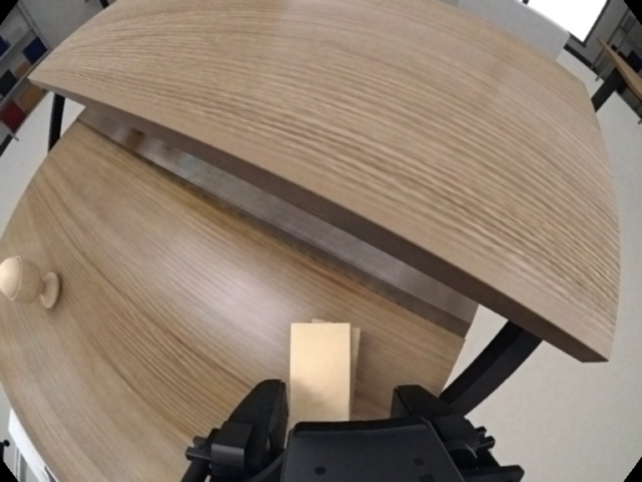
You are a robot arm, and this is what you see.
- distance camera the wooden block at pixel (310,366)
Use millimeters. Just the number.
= 121
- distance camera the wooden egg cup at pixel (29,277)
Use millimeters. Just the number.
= 147
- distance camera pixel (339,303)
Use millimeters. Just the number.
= 189
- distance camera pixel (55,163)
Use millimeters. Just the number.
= 258
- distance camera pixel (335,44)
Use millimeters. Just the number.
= 95
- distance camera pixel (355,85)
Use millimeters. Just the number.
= 84
